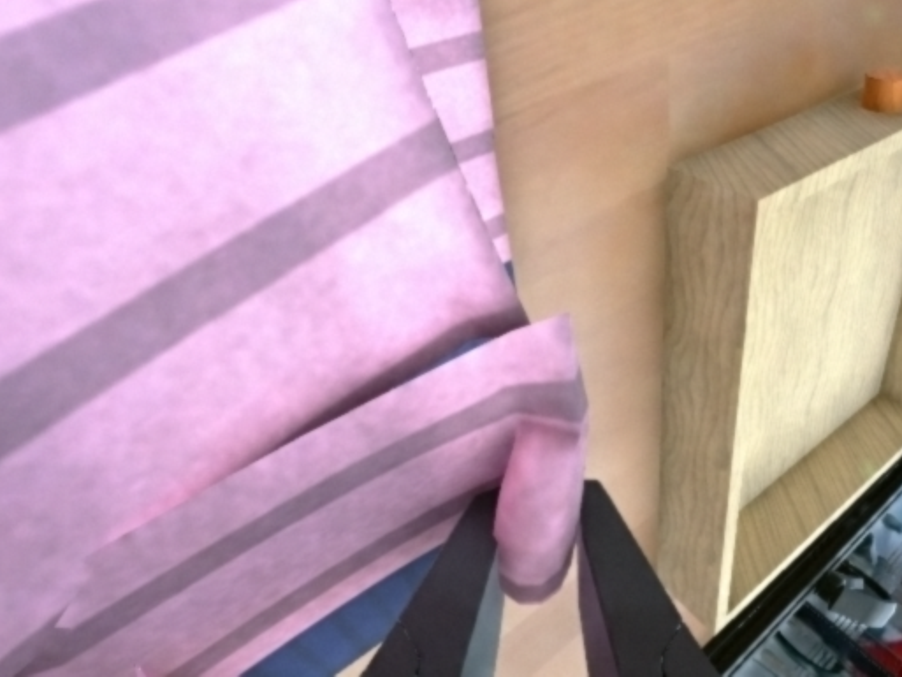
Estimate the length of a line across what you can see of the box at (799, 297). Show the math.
Physical size: about 26.9 cm
Endpoints: (702, 624), (867, 72)
Size in the image = sqrt((867 - 702)^2 + (624 - 72)^2) = 576 px
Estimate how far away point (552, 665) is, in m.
0.318
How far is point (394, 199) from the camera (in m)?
0.088
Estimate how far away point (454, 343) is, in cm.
10.1
